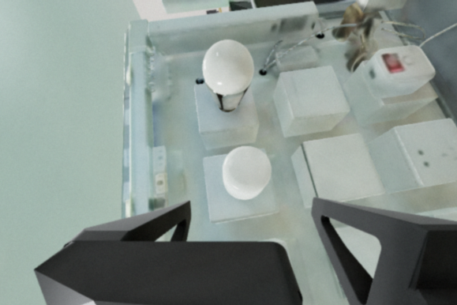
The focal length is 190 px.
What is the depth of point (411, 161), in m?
0.253
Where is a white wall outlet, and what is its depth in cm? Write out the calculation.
Location: (424, 151)
Edge pixels: (419, 122), (431, 185)
Size in pixels = √((431 − 419)² + (185 − 122)²) = 64 px
Physical size ≈ 9.1 cm
Distance = focal length × physical size ÷ size in pixels = 190 × 9.1 ÷ 64 = 27.0 cm
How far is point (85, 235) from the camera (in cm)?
6.1
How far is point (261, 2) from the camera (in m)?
0.460
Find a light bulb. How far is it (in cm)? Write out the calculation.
Location: (234, 69)
Edge pixels: (206, 86), (253, 61)
Size in pixels = √((253 − 206)² + (86 − 61)²) = 53 px
Physical size ≈ 5.9 cm
Distance = focal length × physical size ÷ size in pixels = 190 × 5.9 ÷ 53 = 21.2 cm
